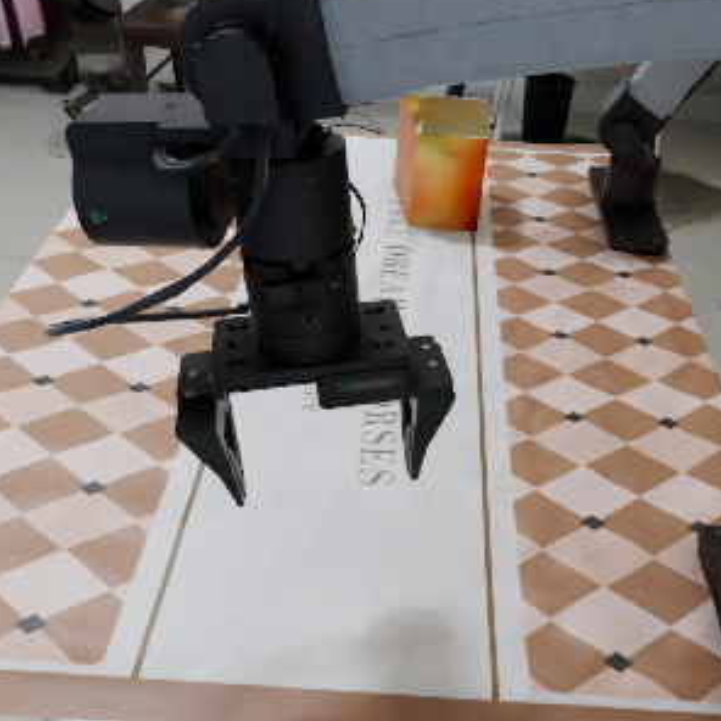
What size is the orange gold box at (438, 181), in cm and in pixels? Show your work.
Real size ≈ 15.9 cm
Opposite edges: (434, 228), (446, 97)
Size in the image = √((446 − 434)² + (228 − 97)²) = 132 px
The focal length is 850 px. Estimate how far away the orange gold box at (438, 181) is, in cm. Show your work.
Distance = focal length × real size / size in the image = 850 × 15.9 / 132 = 102.4 cm
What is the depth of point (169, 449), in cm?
70.0
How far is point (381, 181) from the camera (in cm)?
111.0
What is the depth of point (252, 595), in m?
0.592
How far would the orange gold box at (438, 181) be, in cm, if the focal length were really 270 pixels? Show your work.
Distance = focal length × real size / size in the image = 270 × 15.9 / 132 = 32.5 cm
